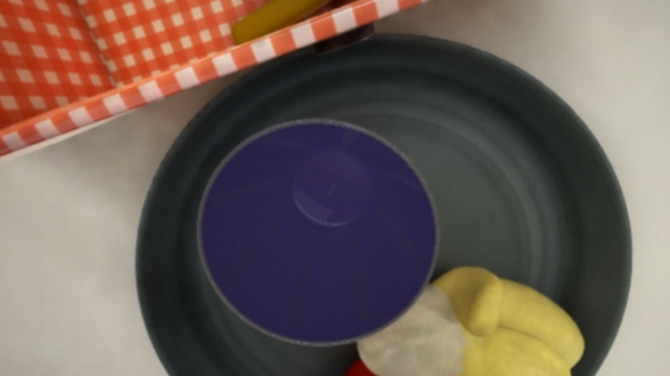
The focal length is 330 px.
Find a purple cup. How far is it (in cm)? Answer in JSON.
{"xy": [358, 212], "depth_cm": 18.6}
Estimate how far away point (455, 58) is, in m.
0.142
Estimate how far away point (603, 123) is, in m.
0.179
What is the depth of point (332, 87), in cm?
16.9
